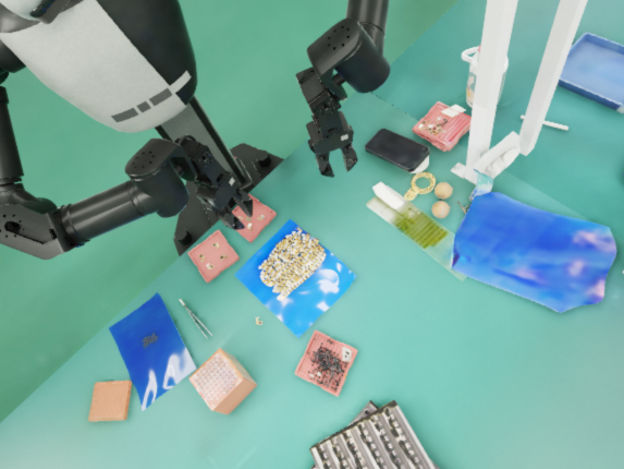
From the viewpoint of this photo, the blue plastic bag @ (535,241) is 97.2cm away.
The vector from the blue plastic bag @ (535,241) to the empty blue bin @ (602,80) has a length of 46.7cm.
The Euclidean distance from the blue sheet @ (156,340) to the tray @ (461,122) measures 89.4cm.
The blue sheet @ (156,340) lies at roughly 105.3cm from the camera.
